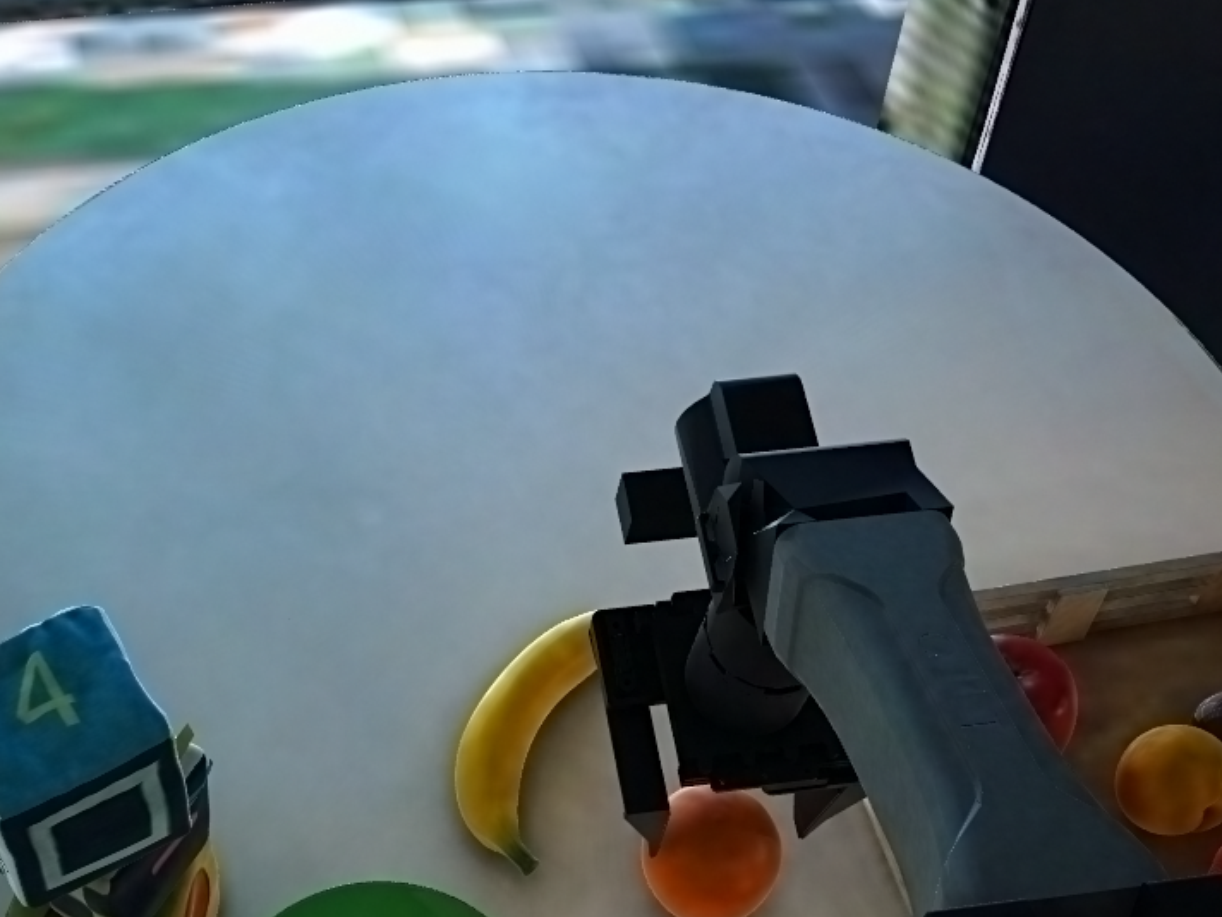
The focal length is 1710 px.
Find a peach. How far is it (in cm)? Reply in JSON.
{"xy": [1166, 790], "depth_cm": 90.6}
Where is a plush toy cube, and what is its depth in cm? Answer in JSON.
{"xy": [33, 785], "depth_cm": 67.1}
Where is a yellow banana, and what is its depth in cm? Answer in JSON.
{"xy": [568, 646], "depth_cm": 96.9}
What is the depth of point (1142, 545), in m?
1.08
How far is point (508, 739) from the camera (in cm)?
92.9
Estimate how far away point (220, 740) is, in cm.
97.0
